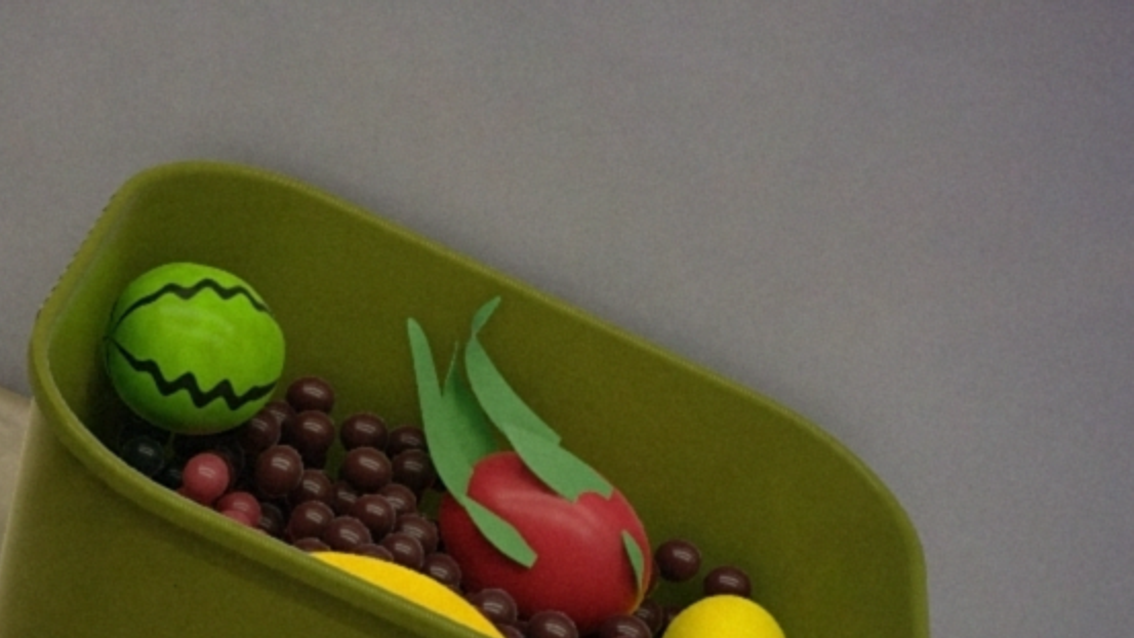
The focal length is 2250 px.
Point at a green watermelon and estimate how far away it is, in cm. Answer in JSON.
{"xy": [158, 351], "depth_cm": 93.2}
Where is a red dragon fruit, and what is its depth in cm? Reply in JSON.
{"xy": [560, 536], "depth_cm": 95.5}
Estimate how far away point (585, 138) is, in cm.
98.7
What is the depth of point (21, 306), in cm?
108.1
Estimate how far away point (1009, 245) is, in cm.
98.1
